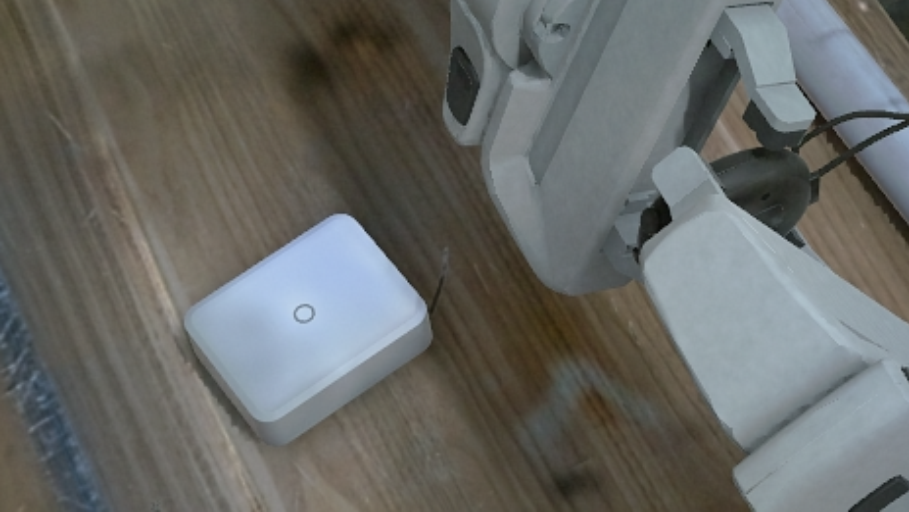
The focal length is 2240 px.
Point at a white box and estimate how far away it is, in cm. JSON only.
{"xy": [318, 308], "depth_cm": 106.5}
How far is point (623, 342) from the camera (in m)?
1.074
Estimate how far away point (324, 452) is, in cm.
105.5
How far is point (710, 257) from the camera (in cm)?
71.3
